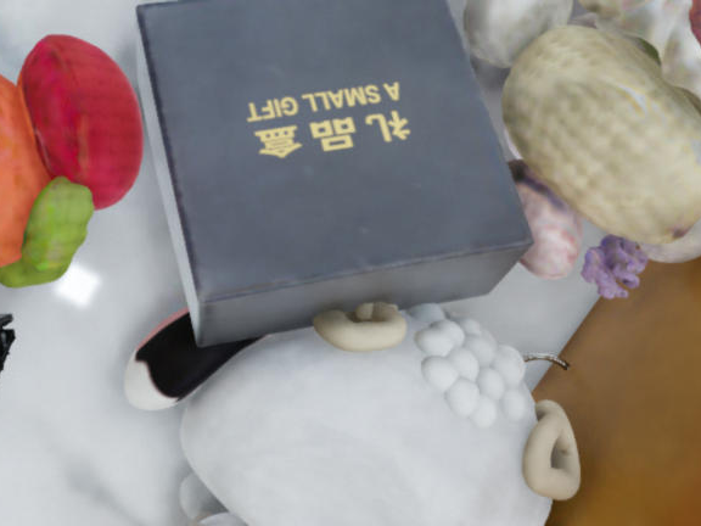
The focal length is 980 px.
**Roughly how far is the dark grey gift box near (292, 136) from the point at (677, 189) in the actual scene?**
3.3 inches

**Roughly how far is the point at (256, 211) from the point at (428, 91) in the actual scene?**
2.0 inches

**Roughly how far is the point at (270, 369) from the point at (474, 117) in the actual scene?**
2.8 inches

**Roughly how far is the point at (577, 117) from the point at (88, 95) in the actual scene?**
4.0 inches

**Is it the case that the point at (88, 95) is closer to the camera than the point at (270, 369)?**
yes

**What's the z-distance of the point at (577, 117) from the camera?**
8.3 inches

